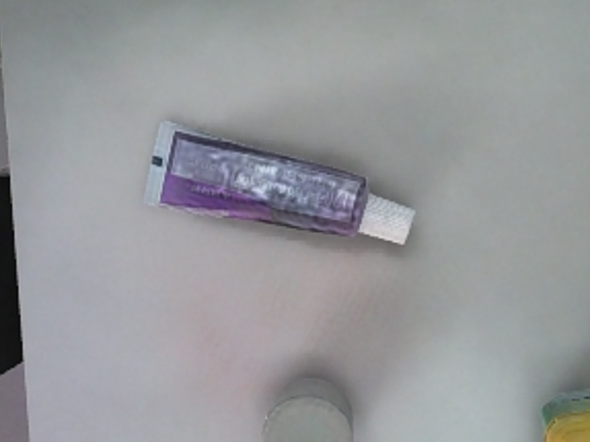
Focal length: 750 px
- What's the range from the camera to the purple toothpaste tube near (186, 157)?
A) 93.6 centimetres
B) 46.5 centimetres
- B
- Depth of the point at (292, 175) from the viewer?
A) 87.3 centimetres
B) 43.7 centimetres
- B
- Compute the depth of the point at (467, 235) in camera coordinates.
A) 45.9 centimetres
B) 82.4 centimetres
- A
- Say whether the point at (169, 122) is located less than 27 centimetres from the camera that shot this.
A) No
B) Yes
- A
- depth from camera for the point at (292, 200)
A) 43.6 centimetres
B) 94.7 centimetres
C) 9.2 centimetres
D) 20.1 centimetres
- A
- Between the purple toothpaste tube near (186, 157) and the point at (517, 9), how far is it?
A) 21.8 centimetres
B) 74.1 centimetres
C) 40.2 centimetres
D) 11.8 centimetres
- A
